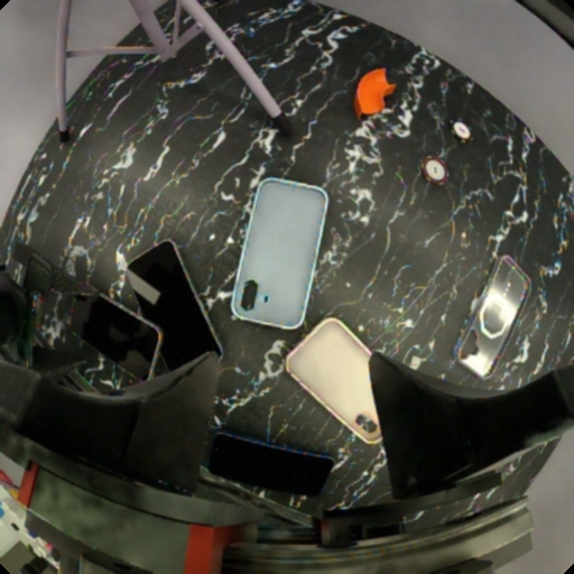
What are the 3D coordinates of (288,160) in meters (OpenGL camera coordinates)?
(0.002, 0.143, -0.289)

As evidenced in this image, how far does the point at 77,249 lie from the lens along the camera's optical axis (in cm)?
29.3

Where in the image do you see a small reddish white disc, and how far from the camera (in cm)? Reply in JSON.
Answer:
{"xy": [432, 170], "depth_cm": 28.1}

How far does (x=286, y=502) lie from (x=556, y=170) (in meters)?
0.675

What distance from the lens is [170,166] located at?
291 millimetres

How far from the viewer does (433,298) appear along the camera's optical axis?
11.19 inches

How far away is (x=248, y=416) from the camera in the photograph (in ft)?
0.942

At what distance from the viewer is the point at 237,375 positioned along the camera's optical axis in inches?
11.33

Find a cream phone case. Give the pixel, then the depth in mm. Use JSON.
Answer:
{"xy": [329, 368], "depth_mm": 282}

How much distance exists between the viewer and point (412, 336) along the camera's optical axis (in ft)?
0.933

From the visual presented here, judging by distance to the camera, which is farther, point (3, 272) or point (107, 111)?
point (107, 111)

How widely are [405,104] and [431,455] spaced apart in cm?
38.4

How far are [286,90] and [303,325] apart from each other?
293mm

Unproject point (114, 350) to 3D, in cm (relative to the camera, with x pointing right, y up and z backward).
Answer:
(-20.4, -7.5, -27.6)

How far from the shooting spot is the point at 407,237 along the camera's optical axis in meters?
0.285

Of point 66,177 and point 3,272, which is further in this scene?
point 66,177

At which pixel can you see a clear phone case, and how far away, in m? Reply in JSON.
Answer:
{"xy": [493, 318], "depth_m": 0.278}

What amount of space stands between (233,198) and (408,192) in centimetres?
20.1

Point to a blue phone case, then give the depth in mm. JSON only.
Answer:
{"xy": [299, 231], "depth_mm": 284}

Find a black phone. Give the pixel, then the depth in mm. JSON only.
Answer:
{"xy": [100, 317], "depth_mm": 278}

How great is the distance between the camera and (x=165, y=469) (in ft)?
0.240

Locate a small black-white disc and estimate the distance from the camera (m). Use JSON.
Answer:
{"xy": [463, 130], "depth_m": 0.281}
